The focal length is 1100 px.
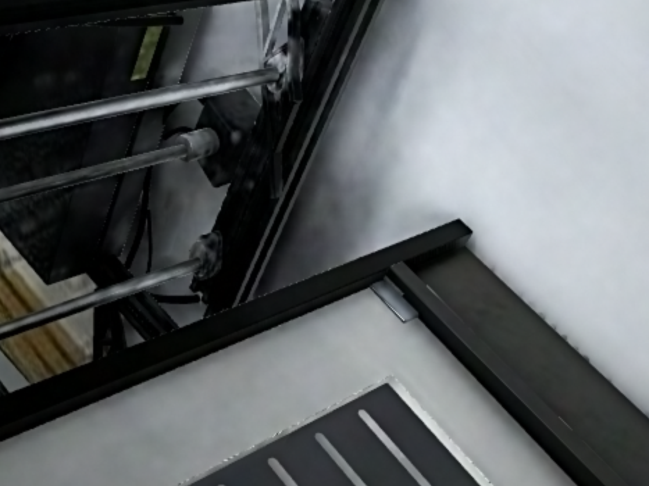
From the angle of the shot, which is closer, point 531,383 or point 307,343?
point 307,343

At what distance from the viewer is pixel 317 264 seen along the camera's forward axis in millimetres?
759

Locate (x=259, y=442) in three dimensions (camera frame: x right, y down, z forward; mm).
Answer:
(-29, 89, 491)

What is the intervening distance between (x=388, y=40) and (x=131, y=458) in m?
0.325

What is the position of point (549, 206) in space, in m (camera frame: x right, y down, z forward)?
(0.125, -0.021, 0.625)

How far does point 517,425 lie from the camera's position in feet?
1.867

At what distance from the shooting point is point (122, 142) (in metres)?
0.799

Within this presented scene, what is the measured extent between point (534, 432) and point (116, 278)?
0.405 m

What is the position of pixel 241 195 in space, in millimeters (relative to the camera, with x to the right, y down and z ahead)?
(-56, -32, 746)

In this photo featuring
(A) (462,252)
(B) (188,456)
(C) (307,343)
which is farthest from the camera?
(A) (462,252)

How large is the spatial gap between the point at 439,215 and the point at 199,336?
22.0 centimetres

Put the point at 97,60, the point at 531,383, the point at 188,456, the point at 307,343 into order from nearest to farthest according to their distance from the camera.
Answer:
the point at 188,456 → the point at 307,343 → the point at 531,383 → the point at 97,60

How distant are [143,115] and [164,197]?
0.283 feet

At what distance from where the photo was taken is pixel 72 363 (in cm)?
99.4

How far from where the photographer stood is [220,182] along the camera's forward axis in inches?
29.07

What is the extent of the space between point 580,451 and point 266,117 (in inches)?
10.71

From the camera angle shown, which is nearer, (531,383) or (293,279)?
(531,383)

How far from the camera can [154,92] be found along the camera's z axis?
59.9cm

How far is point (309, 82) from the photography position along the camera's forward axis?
2.214ft

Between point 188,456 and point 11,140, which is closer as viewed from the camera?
point 188,456

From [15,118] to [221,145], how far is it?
0.209 meters

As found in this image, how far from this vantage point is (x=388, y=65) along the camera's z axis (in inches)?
26.62

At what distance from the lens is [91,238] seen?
0.850 meters
